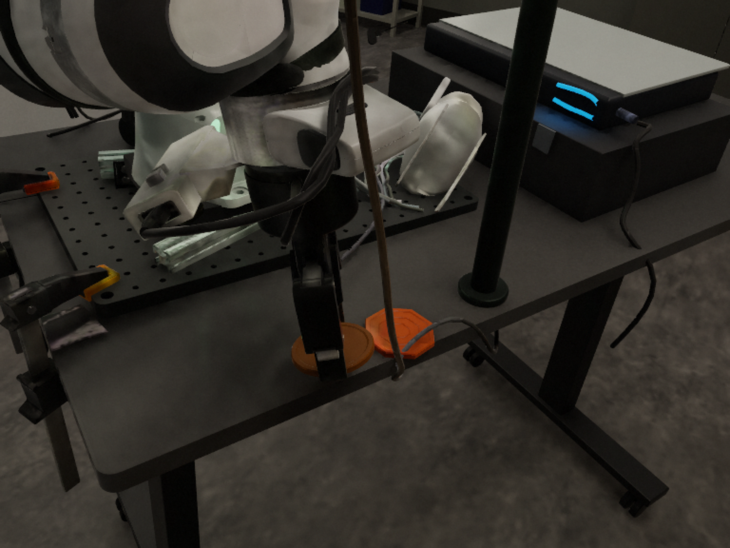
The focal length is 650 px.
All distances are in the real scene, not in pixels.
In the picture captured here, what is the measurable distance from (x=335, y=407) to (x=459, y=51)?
1007mm

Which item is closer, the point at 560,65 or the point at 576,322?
the point at 560,65

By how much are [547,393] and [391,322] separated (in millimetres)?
1317

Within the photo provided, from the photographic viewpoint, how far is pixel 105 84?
0.309 metres

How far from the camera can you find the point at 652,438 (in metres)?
1.661

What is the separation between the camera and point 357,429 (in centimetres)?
160.4

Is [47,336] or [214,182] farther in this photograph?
[47,336]

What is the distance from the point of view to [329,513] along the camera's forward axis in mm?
1402

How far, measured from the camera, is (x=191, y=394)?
0.520m

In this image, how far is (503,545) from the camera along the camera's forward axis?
1372mm

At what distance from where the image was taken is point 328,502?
142.4cm

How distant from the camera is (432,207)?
0.766 metres

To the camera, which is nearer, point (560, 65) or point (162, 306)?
point (162, 306)

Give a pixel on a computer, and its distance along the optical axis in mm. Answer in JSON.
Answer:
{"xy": [624, 64], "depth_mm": 860}

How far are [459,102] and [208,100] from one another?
1.739 ft

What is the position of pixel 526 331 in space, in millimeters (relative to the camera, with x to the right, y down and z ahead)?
(495, 177, 1982)

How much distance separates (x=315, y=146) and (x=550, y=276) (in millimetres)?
394

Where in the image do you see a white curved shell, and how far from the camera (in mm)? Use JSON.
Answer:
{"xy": [432, 155], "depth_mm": 770}

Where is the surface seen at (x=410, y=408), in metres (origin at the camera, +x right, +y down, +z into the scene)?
(0.117, 0.349, 1.677)
